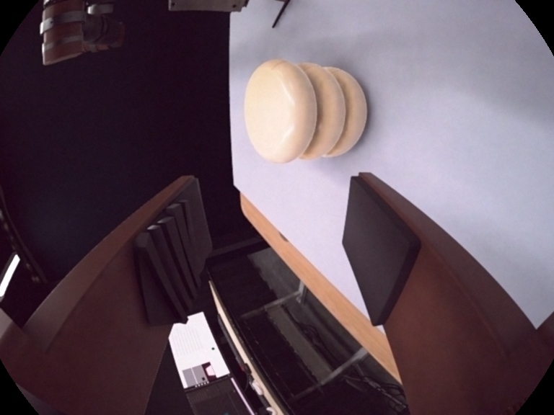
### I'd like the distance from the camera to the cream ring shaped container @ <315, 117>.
0.162 m

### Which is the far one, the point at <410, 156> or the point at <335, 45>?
the point at <335, 45>

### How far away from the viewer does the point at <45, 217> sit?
0.822 m

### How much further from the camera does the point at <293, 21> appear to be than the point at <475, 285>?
0.218 m

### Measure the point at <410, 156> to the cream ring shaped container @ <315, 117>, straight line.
0.094 m

